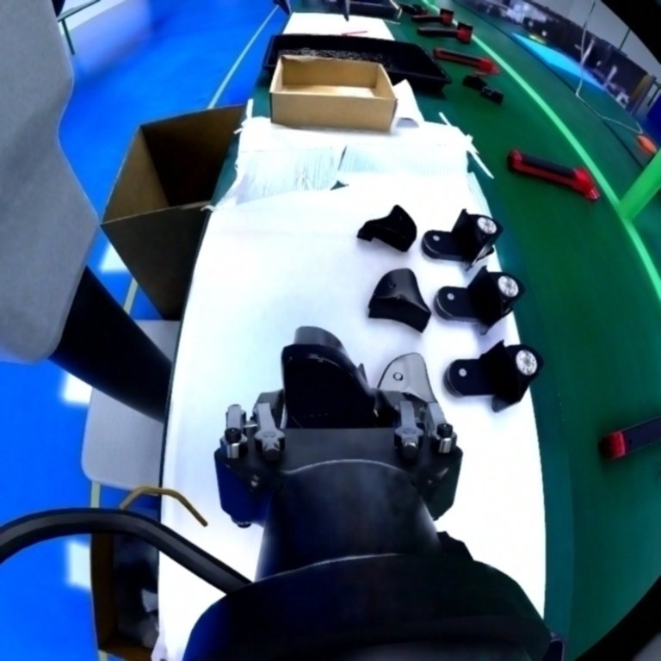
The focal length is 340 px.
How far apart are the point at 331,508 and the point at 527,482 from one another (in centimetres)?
34.5

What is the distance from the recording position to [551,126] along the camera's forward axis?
712 millimetres

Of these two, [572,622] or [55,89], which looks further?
[572,622]

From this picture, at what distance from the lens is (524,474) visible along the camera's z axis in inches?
12.16

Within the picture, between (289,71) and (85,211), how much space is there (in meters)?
0.563

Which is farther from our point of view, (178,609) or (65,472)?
(65,472)

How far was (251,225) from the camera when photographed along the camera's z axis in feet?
1.396

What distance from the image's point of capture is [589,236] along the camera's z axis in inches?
20.33

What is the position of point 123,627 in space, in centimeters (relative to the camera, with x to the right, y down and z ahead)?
(-55.8, 80.2, 54.3)

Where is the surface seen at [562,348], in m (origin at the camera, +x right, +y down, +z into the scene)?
(0.326, 0.025, 0.402)

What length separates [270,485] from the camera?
9.6 cm

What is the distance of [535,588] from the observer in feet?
0.820

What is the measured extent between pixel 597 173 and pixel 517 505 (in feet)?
2.601

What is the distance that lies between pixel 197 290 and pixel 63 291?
15.8 centimetres

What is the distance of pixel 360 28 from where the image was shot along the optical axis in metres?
0.910

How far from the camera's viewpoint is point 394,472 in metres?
0.088

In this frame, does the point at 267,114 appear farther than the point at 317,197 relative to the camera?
Yes
